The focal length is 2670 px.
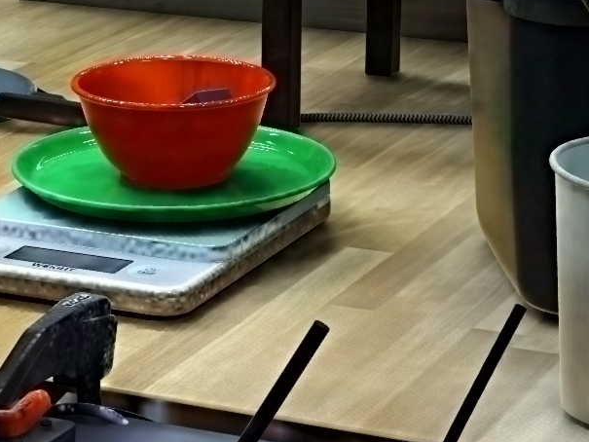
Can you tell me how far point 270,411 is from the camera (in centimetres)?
85.4

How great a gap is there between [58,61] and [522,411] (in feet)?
2.345

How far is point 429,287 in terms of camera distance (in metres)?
1.370

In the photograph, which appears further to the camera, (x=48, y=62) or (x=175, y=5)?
(x=175, y=5)

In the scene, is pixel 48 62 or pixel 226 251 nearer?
pixel 226 251

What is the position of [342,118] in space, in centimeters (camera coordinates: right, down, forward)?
(3.0, -6.4, 167.8)

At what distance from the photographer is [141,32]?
6.304 feet

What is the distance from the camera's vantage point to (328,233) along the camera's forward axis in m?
1.459

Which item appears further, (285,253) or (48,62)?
(48,62)

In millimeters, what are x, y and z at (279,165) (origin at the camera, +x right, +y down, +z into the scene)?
(-8, -30, 1475)

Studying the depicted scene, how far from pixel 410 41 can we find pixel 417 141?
0.267 meters

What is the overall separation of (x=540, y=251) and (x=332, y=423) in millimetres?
168

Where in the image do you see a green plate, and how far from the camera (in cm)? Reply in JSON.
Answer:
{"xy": [49, 171], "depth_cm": 146.3}

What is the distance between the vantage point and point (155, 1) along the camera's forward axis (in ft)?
6.494

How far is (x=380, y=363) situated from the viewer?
1.262 metres

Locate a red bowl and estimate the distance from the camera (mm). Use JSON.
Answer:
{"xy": [149, 97], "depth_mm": 1480}

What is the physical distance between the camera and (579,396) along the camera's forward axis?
46.44 inches

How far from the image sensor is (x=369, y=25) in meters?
1.787

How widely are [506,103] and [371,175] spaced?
27.5 cm
